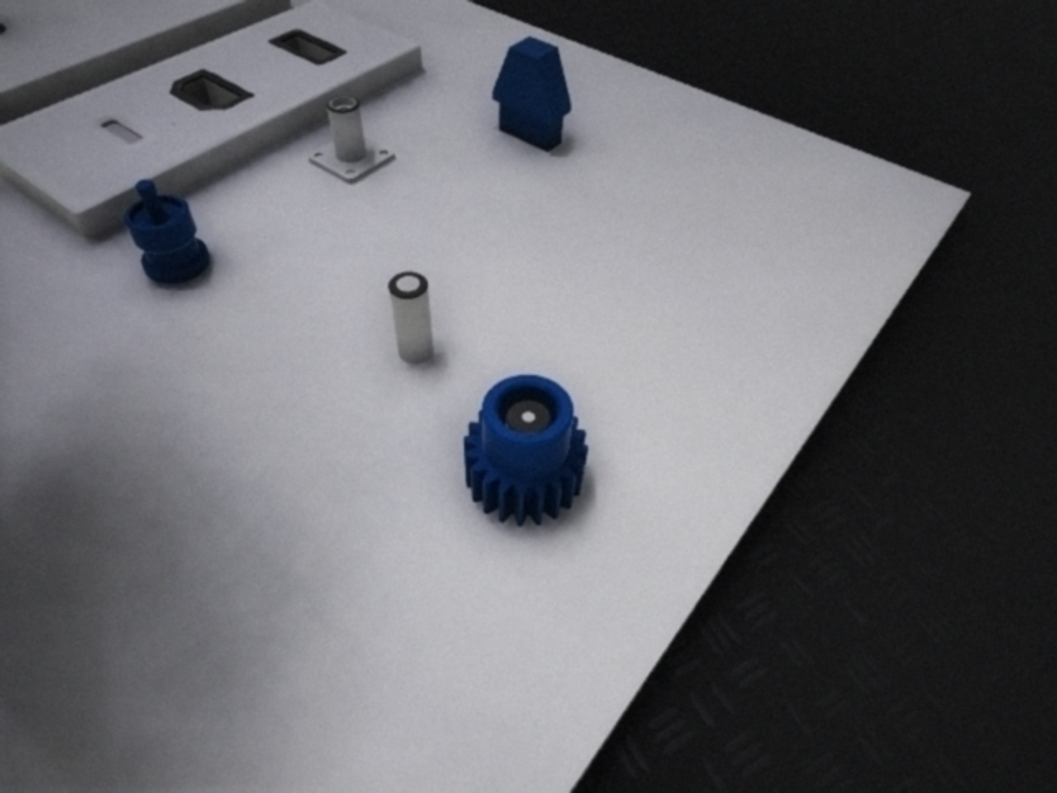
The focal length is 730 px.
Before the grasp: does the blue block located at (522, 108) fit within a 1 cm grip aperture? Return a boolean.
Answer: false
